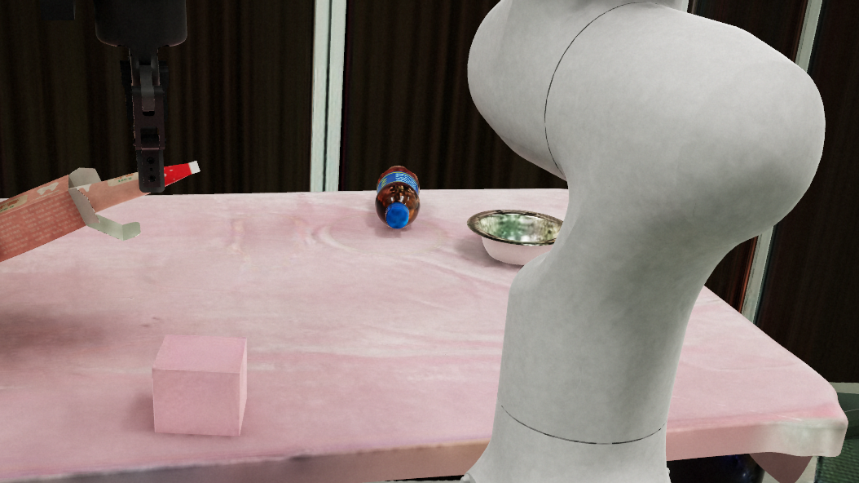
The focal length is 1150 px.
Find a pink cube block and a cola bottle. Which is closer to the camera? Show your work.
Pink cube block: pixel (213, 382), depth ~ 96.8 cm
Cola bottle: pixel (400, 188), depth ~ 147.7 cm
Depths: 96.8 < 147.7
Closer: pink cube block
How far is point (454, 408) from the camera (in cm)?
107.0
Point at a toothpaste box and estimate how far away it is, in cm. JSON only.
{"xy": [20, 224], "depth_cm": 100.3}
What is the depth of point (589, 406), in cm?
68.6
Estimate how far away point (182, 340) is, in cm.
101.1
